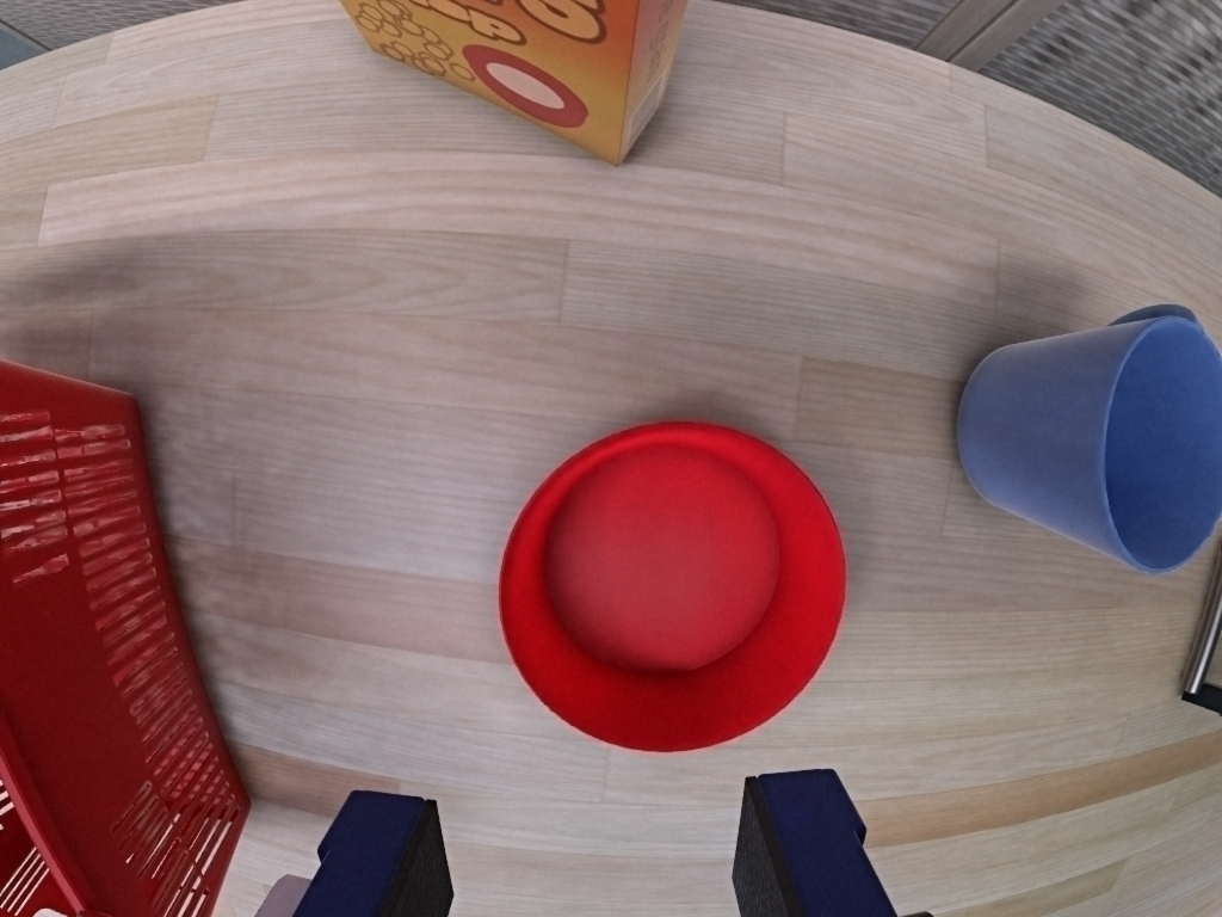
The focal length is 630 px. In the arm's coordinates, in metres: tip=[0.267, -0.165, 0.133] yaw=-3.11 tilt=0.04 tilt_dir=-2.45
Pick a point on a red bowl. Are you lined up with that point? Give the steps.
Red bowl: at (623, 640)
Spot straight below the gripper: (589, 543)
Error right in the picture ≈ 0.014 m
Error up in the picture ≈ -0.042 m
Picture right, in the arm's axes = (cos(yaw), sin(yaw)) = (cos(-3.11), sin(-3.11)) = (-1.000, -0.032)
Picture up, in the arm's axes = (-sin(yaw), cos(yaw)) = (0.032, -1.000)
Move = error right * picture right + error up * picture up = 0.014 * (-1.000, -0.032) + (-0.042) * (0.032, -1.000) = (-0.015, 0.042) m
New position = tip + move = (0.267, -0.165) + (-0.015, 0.042) = (0.252, -0.123) m
Distance to move = sqrt((-0.015)^2 + 0.042^2) = 0.045 m
Lined up (within 0.02 m)? 0.045 >= 0.02, so no
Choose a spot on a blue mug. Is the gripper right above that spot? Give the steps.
Blue mug: at (1055, 445)
Spot straight below the gripper: (589, 543)
Error right in the picture ≈ 0.157 m
Error up in the picture ≈ 0.046 m
Picture right, in the arm's axes = (cos(yaw), sin(yaw)) = (cos(-3.11), sin(-3.11)) = (-1.000, -0.032)
Picture up, in the arm's axes = (-sin(yaw), cos(yaw)) = (0.032, -1.000)
Move = error right * picture right + error up * picture up = 0.157 * (-1.000, -0.032) + 0.046 * (0.032, -1.000) = (-0.156, -0.051) m
New position = tip + move = (0.267, -0.165) + (-0.156, -0.051) = (0.111, -0.216) m
Distance to move = sqrt((-0.156)^2 + (-0.051)^2) = 0.164 m
Lined up (within 0.02 m)? 0.164 >= 0.02, so no
